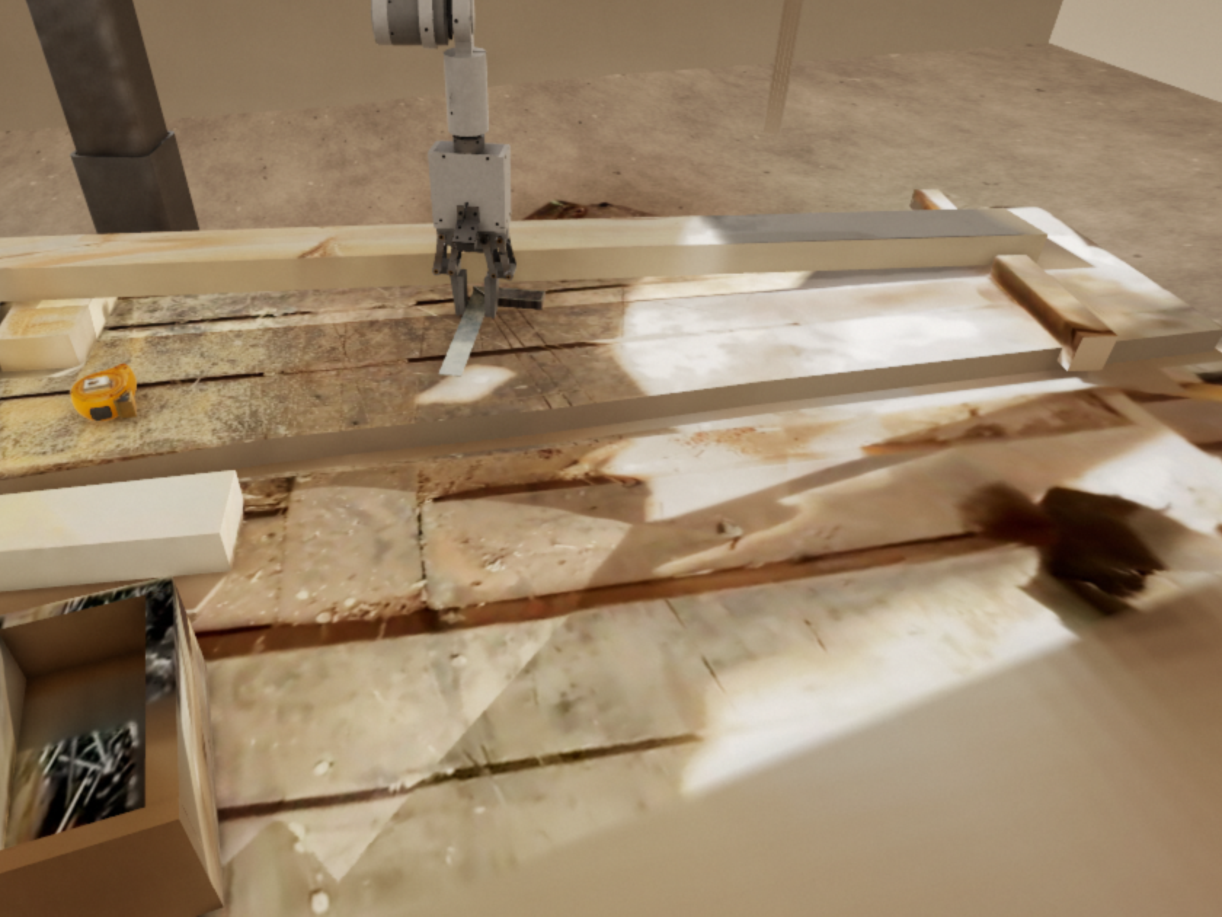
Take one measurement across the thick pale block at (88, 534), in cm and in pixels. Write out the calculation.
Physical span ≈ 10.2 cm
Endpoints: (84, 486), (93, 583)
Apparent span = sqrt((93 - 84)^2 + (583 - 486)^2) = 97 px
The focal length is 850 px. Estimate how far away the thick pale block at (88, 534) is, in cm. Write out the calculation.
Depth = focal length * physical span / apparent span = 850 * 10.2 / 97 = 89.4 cm
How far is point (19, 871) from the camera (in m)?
0.50
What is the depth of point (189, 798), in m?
0.56
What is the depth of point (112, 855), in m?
0.52
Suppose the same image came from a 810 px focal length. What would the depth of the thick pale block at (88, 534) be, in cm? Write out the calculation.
Depth = focal length * physical span / apparent span = 810 * 10.2 / 97 = 85.2 cm
